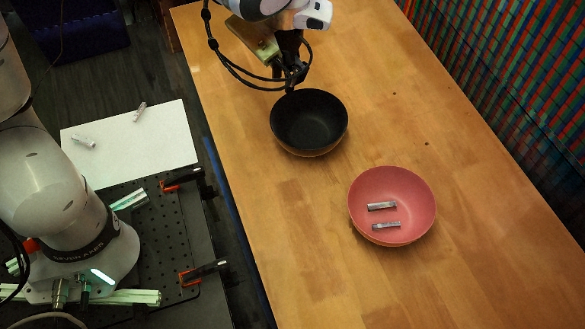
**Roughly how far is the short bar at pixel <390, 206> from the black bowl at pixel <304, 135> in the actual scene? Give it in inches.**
roughly 10.1 inches

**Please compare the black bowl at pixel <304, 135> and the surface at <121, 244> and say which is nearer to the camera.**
the surface at <121, 244>

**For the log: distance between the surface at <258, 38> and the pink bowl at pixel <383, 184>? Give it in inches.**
roughly 15.4 inches

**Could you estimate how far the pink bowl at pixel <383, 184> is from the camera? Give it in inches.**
roughly 38.2 inches

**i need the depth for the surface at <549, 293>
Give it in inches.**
roughly 33.8 inches

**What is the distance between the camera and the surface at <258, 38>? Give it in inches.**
roughly 33.1 inches

